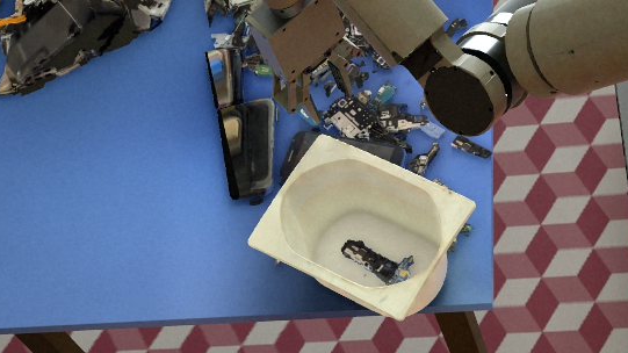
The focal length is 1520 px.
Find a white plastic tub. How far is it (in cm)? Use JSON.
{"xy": [309, 228], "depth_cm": 172.6}
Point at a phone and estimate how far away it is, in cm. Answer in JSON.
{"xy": [238, 145], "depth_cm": 182.3}
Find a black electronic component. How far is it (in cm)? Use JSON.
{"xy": [391, 271], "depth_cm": 169.9}
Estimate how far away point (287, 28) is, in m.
1.50
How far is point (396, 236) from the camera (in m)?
1.72
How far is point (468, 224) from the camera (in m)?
1.70
